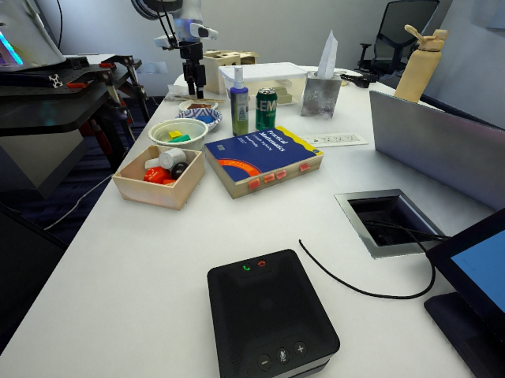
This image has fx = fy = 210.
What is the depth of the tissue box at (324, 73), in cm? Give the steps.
Actual size: about 11.7 cm
Edge pixels: (307, 71), (340, 76)
Apparent size = sqrt((340 - 307)^2 + (76 - 71)^2) = 33 px
Depth = focal length * actual size / apparent size = 210 * 11.7 / 33 = 74.5 cm
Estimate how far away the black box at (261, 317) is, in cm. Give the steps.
Actual size: about 11.8 cm
Edge pixels: (213, 324), (324, 309)
Apparent size = sqrt((324 - 213)^2 + (324 - 309)^2) = 112 px
Depth = focal length * actual size / apparent size = 210 * 11.8 / 112 = 22.1 cm
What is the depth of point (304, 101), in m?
0.76
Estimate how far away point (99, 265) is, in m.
0.34
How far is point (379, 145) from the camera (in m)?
0.58
